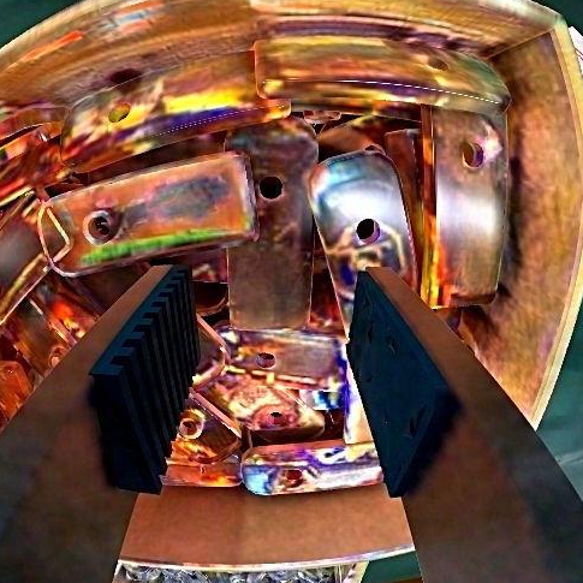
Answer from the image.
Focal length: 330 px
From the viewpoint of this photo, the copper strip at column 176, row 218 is 82 mm away.
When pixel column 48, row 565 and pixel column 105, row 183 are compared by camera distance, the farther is pixel column 105, row 183.
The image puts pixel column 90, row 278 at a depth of 94 mm.
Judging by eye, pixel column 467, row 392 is 32 mm from the camera.
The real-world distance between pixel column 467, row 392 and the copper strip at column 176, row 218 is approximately 76 mm.
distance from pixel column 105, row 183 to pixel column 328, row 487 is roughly 130 mm
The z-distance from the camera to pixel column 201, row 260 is 98 mm.
